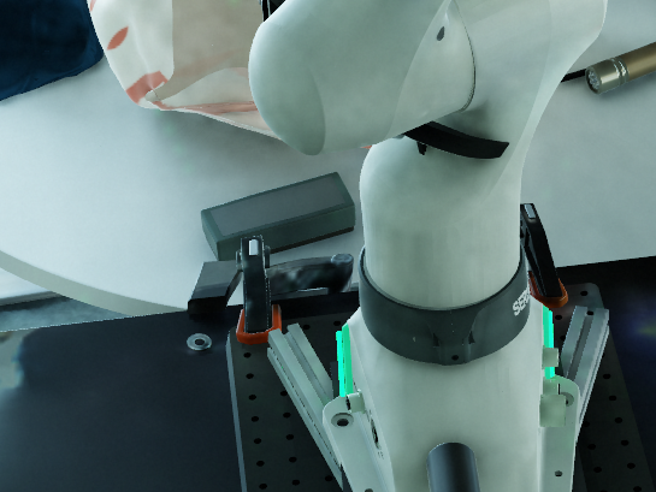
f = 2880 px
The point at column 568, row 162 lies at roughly 2.5 m from the camera.
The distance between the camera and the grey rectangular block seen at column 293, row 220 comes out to 2.4 m.
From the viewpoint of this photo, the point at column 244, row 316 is 2.2 m away.
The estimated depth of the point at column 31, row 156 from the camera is 2.6 m.
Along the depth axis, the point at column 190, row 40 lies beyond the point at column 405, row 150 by 0.6 m.
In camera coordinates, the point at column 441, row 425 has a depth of 2.0 m.
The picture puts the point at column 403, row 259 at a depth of 2.0 m.
